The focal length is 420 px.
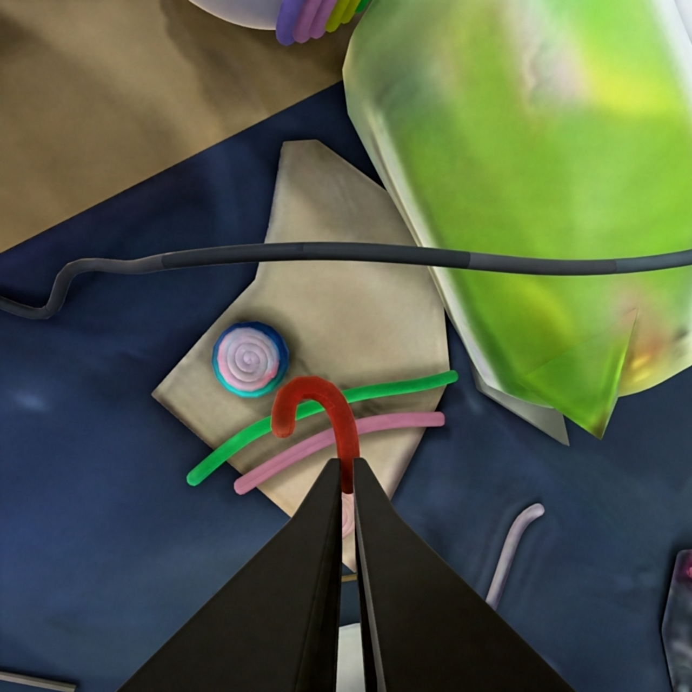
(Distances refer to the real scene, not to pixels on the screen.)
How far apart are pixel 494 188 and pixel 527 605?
0.206 m

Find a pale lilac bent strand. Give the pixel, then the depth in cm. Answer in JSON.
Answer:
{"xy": [496, 592], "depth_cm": 20.2}

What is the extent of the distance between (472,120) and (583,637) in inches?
10.32

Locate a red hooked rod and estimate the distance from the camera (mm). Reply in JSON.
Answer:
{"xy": [342, 408], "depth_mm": 111}

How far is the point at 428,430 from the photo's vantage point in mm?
197

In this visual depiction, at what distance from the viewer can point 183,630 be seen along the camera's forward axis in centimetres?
5.0

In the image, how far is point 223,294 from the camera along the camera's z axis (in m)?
0.170

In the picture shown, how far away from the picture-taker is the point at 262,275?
0.166 metres

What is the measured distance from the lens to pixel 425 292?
0.620 ft

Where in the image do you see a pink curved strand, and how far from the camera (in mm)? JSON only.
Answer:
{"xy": [285, 461], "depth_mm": 165}

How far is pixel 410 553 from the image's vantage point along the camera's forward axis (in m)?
0.065

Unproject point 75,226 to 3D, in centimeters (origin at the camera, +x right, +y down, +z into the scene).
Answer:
(-10.0, -4.4, 15.5)

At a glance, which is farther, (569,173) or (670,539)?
(670,539)

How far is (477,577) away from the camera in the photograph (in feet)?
0.674

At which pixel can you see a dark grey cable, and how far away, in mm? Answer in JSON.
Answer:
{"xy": [394, 257], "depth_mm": 90}

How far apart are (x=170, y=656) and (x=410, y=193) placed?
145 millimetres

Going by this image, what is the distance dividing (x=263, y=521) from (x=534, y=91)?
0.605 feet

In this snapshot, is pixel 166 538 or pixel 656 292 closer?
pixel 656 292

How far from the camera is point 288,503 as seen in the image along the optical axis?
0.172 metres

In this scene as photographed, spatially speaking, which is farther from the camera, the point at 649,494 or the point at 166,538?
the point at 649,494

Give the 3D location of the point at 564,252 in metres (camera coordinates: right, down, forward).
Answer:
(0.072, -0.031, 0.137)
